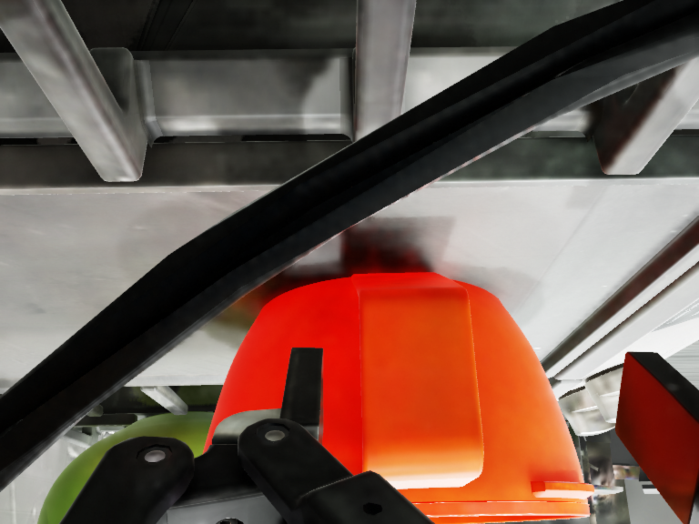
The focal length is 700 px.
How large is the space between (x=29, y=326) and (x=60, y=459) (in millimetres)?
892

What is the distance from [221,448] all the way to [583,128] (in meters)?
0.115

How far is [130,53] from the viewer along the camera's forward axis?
0.515 feet

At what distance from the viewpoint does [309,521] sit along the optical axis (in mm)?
93

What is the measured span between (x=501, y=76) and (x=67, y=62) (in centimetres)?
8.4

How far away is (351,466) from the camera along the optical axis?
0.642 ft

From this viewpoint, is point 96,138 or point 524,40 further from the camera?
point 524,40

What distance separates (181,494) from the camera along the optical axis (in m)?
0.105

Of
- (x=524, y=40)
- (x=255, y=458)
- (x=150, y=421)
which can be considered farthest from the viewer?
(x=150, y=421)

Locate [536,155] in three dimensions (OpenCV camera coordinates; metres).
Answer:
(0.046, -0.026, 0.172)

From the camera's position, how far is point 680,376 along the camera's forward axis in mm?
147

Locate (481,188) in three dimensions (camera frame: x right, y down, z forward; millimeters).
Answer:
(34, -19, 182)

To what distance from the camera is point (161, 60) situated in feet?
0.527

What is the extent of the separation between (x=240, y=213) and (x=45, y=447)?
0.033 meters

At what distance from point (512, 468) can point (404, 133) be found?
0.157 metres

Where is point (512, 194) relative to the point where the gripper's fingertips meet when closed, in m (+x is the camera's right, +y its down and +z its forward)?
(0.015, -0.046, 0.015)

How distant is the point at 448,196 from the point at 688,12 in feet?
0.390

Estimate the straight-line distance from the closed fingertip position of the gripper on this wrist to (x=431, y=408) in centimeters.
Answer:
1.2

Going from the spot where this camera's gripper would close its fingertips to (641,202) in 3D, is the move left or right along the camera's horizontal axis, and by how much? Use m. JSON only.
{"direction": "right", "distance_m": 0.055}

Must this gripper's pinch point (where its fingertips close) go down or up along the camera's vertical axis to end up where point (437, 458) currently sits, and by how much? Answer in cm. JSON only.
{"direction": "down", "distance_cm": 1.9}

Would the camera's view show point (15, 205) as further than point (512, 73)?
Yes

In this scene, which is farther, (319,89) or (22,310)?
(22,310)

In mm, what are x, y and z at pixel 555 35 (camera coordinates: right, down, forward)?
(21, -23, 71)

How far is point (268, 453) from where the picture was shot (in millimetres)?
109

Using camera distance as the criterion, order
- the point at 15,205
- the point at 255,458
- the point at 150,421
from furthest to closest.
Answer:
the point at 150,421 > the point at 15,205 > the point at 255,458

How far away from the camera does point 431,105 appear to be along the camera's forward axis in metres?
0.072

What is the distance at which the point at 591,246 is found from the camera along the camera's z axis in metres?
0.227
